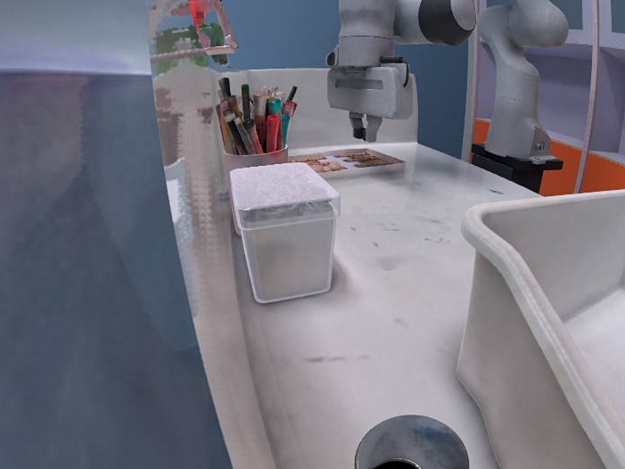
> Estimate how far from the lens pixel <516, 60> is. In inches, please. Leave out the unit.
22.8
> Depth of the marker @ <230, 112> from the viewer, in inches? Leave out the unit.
11.1
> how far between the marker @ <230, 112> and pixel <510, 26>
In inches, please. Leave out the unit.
27.2
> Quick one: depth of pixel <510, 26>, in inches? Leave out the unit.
21.4
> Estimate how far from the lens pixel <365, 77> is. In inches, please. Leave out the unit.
17.7
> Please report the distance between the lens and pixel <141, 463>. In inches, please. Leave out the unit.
9.2
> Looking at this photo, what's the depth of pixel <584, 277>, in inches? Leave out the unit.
7.8
